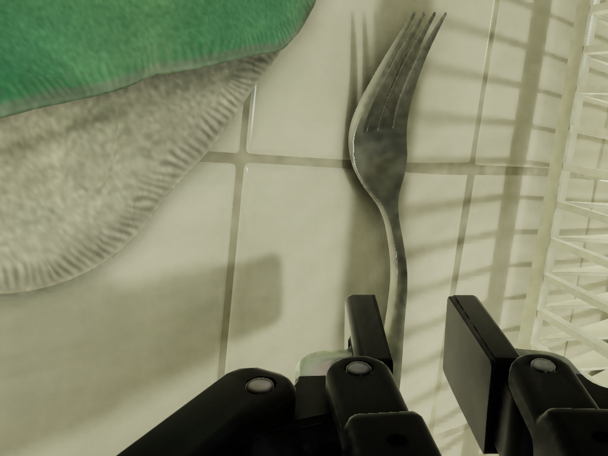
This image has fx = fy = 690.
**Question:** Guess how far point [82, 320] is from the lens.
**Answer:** approximately 16.6 centimeters

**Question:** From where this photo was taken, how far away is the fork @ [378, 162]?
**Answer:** approximately 22.2 centimeters

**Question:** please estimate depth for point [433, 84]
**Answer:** approximately 23.8 centimeters

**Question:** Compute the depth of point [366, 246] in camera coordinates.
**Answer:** approximately 23.1 centimeters

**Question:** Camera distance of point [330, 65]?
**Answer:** approximately 20.4 centimeters

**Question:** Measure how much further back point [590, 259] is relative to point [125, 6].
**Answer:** approximately 10.4 centimeters

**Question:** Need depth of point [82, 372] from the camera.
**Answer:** approximately 16.9 centimeters

